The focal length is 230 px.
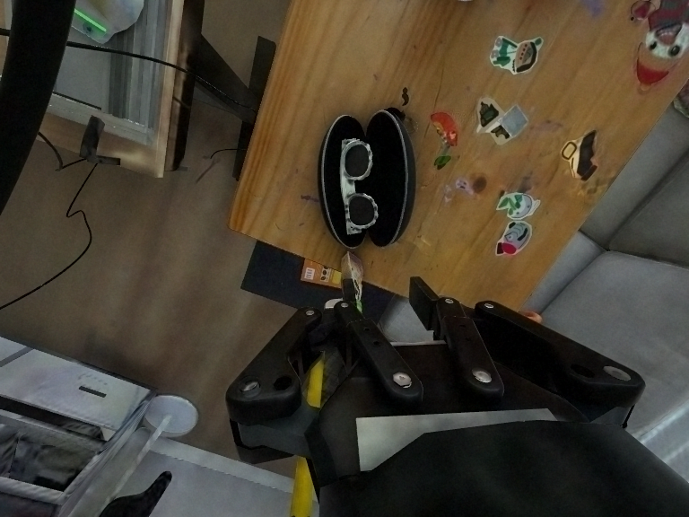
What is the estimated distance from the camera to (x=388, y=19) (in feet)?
0.884

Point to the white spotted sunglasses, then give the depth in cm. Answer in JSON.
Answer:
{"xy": [352, 153], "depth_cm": 29.1}

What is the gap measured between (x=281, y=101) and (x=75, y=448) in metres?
1.972

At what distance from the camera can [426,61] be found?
284mm

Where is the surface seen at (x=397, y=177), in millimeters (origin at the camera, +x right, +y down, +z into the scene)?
(71, -107, 301)

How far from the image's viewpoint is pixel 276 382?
7.7 cm

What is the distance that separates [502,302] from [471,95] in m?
0.325

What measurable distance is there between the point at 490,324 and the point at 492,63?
0.348m

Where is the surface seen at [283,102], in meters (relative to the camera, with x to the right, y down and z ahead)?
(-0.078, -0.198, 0.290)

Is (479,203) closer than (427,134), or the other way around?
(427,134)

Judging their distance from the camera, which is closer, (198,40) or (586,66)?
(586,66)

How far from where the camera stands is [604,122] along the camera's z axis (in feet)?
1.036

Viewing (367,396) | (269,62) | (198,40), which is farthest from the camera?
(269,62)

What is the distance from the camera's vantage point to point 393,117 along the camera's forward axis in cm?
24.8

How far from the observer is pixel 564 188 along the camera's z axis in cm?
34.1

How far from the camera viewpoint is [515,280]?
0.384 meters

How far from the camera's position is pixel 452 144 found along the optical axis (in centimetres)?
31.5

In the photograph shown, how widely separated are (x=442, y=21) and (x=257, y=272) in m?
0.868
